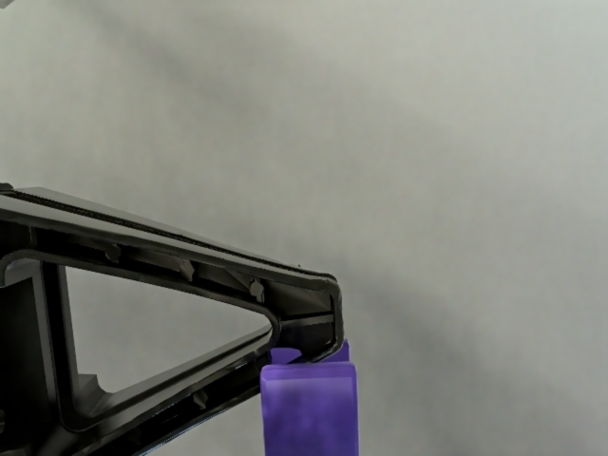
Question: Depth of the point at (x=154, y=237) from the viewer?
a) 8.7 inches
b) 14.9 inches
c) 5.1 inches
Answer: c) 5.1 inches

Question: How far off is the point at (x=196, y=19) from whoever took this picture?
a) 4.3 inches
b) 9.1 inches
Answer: b) 9.1 inches

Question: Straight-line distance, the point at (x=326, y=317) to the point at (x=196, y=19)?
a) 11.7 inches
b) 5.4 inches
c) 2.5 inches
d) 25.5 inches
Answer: b) 5.4 inches

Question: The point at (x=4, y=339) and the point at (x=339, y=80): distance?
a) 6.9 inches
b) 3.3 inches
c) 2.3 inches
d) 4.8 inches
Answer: d) 4.8 inches

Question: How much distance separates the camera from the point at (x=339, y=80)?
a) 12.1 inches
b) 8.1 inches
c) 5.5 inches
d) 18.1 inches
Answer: b) 8.1 inches

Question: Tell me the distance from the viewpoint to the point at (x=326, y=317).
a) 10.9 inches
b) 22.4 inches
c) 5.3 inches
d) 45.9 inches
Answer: c) 5.3 inches

